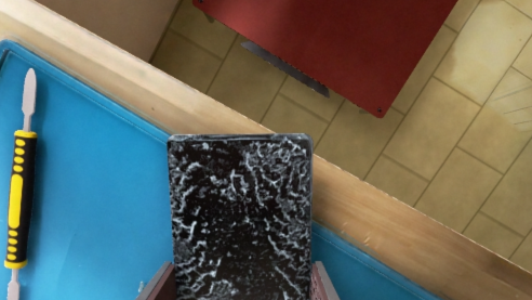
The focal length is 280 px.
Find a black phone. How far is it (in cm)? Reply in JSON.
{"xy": [253, 221], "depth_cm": 14.6}
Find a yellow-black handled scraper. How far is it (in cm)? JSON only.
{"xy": [27, 170], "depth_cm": 15.8}
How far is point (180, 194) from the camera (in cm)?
14.3
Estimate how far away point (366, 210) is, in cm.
17.1
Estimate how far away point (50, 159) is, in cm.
16.4
